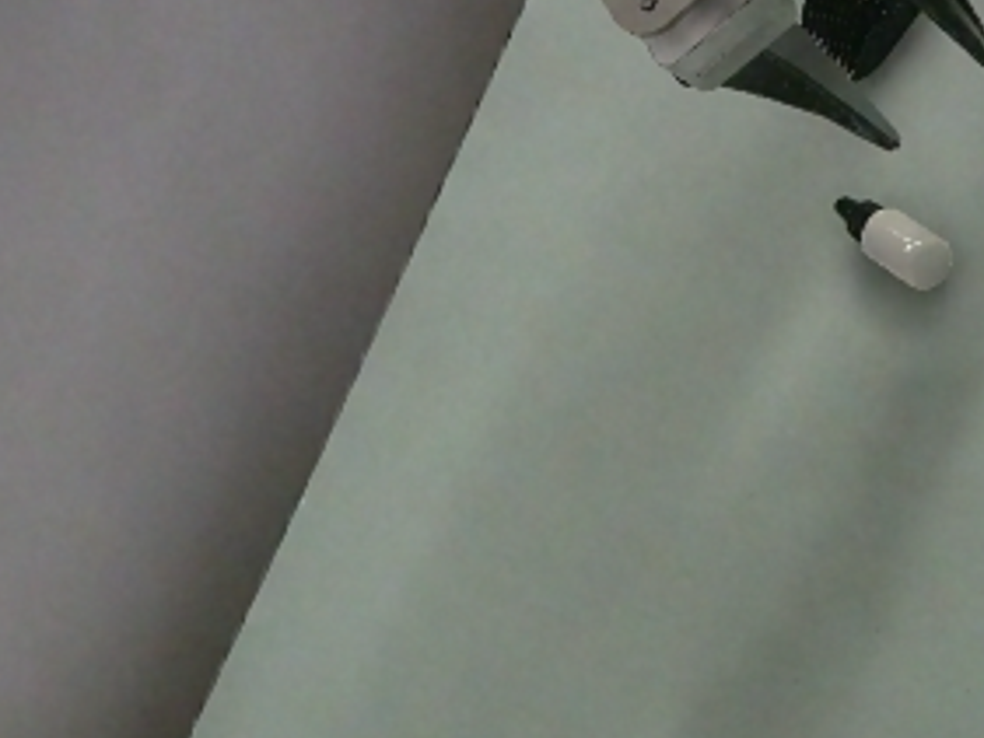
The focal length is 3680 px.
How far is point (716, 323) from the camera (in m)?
1.416
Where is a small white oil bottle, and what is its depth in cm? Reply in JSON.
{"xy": [922, 271], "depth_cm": 133.6}
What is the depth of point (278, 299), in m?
1.575
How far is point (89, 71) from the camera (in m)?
1.472
